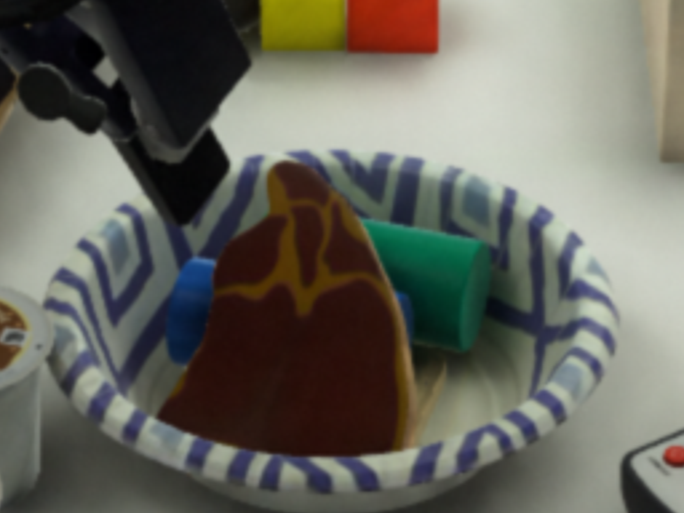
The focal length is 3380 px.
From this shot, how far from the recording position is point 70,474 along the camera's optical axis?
2.907ft

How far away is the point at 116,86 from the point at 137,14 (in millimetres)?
51

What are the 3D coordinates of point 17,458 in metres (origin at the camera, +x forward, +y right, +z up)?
(0.866, -0.083, -0.051)

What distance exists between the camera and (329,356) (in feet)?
2.851

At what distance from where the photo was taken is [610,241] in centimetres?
97.4

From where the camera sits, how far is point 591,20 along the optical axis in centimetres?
107.7

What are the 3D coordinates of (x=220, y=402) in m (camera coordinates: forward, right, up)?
(0.873, -0.031, -0.037)

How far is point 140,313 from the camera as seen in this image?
913mm

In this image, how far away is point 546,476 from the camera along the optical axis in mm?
884

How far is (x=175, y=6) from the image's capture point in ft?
2.392

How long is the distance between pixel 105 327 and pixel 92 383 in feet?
0.142

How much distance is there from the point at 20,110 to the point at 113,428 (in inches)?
8.37

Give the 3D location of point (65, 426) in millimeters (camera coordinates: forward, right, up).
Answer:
(903, -74, -45)

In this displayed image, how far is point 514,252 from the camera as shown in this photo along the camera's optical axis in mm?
918

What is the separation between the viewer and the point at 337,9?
1.051m
